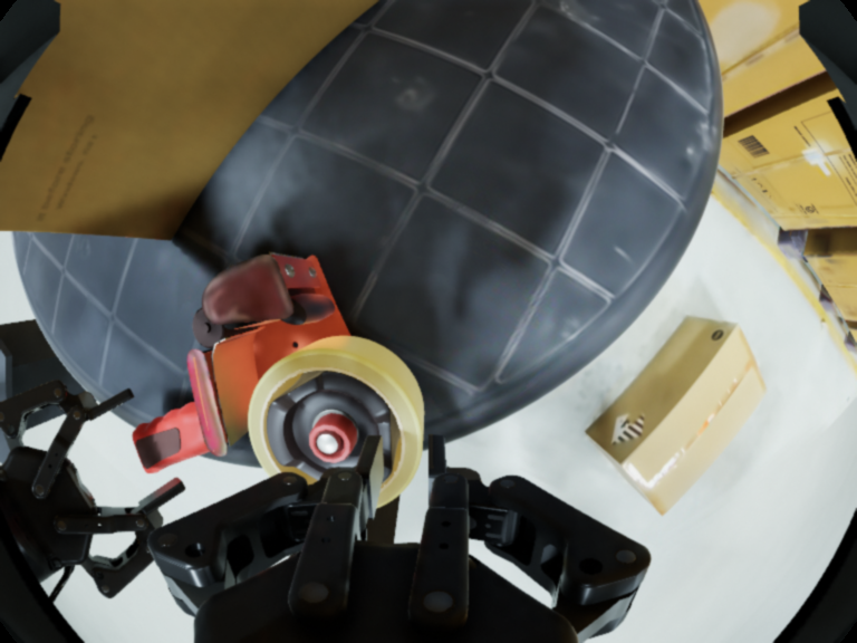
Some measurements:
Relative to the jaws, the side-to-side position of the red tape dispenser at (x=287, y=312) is 0.058 m left.
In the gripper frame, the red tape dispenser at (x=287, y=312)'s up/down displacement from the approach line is 0.065 m up.
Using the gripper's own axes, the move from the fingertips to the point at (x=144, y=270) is 0.222 m left, 0.095 m up and 0.081 m forward.
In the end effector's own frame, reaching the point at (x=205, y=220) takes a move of 0.155 m left, 0.128 m up and 0.081 m forward.
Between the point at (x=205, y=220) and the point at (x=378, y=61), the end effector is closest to the point at (x=205, y=220).
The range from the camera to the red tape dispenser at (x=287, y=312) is 0.167 m.
